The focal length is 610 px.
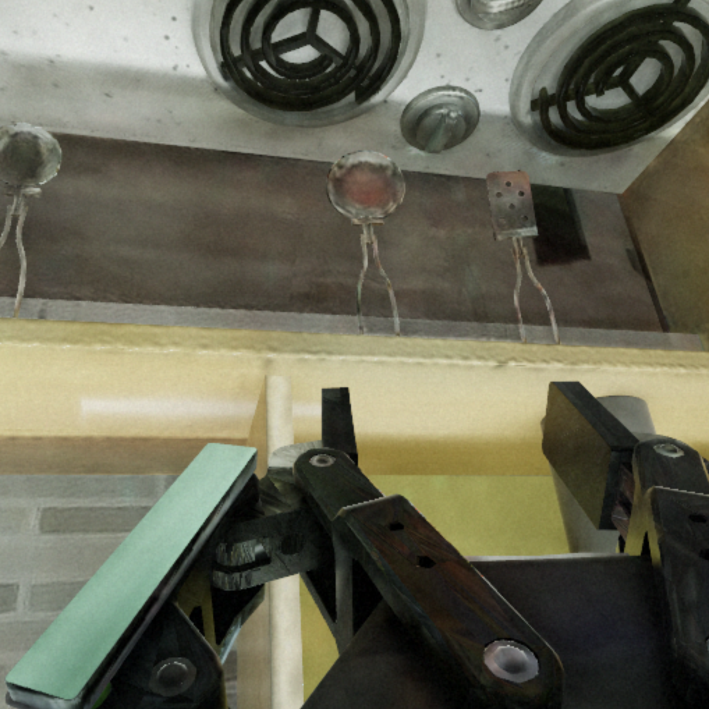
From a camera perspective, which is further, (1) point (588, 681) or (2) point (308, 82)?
(2) point (308, 82)

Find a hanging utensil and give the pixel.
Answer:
(362, 194)

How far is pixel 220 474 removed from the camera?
107 millimetres

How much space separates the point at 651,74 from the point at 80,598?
453 mm

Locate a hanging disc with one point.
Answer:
(27, 151)

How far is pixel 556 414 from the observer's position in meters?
0.159

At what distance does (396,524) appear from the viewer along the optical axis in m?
0.093

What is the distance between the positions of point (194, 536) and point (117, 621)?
0.018 meters

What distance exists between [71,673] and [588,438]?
11.3 cm

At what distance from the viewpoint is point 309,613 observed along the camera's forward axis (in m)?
0.287

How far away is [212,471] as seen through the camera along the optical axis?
108 mm

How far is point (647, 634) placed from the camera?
0.263ft

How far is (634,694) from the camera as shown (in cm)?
7.2

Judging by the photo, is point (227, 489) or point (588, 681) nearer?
point (588, 681)

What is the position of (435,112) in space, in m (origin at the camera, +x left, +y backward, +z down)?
(-0.052, -0.412, -0.159)

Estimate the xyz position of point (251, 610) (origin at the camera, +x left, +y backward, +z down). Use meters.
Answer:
(0.020, -0.115, 0.049)

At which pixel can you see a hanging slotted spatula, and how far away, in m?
[513, 227], 0.393 m

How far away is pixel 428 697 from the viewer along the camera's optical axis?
71mm

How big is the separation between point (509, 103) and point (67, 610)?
0.428m

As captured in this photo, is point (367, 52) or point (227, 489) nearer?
point (227, 489)
